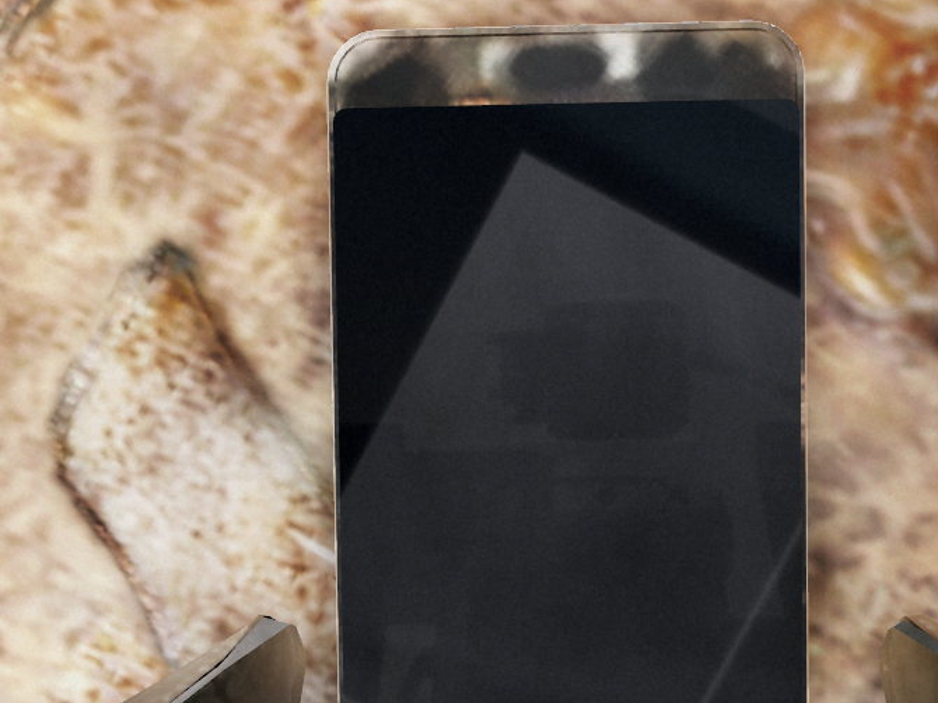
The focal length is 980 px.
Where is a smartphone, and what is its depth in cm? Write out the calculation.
Position in the image: (499, 286)
Endpoints: (333, 413), (806, 406)
Apparent span = sqrt((806 - 333)^2 + (413 - 406)^2) = 473 px
Physical span: about 7.0 cm
Distance from the camera = focal length * physical span / apparent span = 980 * 7.0 / 473 = 14.5 cm
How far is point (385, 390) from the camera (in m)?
0.15
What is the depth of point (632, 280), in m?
0.15
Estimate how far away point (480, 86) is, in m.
0.15
